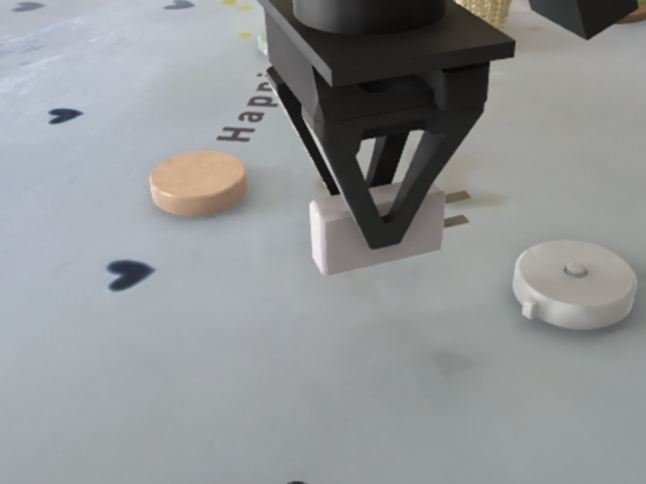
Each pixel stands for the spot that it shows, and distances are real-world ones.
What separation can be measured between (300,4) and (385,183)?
0.320 feet

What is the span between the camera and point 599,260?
1.244ft

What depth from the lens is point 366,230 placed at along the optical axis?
32.7 centimetres

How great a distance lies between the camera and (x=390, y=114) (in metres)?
0.280

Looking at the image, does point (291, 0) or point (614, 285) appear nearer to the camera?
point (291, 0)

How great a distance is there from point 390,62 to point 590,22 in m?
0.100

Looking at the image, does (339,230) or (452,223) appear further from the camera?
(452,223)

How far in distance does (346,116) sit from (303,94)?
22 mm

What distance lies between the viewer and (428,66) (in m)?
0.254

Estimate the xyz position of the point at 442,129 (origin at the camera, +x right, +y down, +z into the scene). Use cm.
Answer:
(4.5, -4.3, 29.4)

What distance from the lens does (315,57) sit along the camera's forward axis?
257mm

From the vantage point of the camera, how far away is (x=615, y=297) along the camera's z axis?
1.165 ft

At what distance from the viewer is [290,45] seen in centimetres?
29.8

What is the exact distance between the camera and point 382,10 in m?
0.263

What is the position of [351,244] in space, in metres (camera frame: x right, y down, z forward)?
(0.012, 0.001, 0.336)

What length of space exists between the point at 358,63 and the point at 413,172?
3.18 inches

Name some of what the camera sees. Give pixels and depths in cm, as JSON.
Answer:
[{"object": "white tape measure", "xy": [611, 304], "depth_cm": 35.2}, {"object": "round tan disc", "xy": [194, 190], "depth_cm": 45.0}]

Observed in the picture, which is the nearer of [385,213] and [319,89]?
[319,89]
